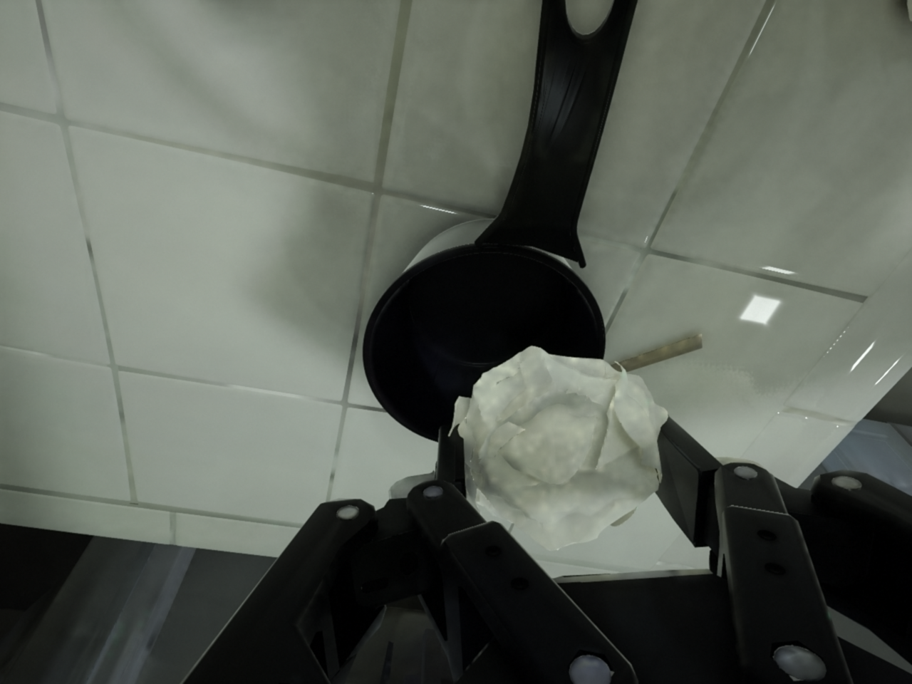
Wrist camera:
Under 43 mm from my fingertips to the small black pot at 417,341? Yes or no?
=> No.
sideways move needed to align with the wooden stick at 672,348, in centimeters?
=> 7.1 cm right, more or less.
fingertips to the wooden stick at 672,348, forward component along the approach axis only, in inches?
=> Around 3.1 in to go.
